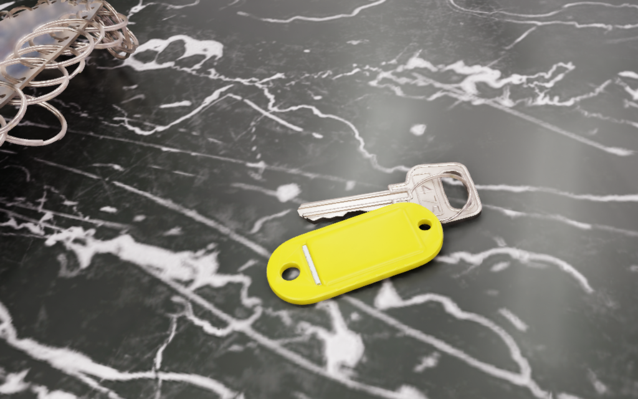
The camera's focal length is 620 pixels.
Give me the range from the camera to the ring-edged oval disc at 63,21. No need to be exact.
20 cm
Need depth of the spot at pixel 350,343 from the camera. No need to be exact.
15 cm
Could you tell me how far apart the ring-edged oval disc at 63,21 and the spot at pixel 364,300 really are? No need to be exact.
13 cm
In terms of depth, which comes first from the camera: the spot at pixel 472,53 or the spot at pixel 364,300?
the spot at pixel 364,300
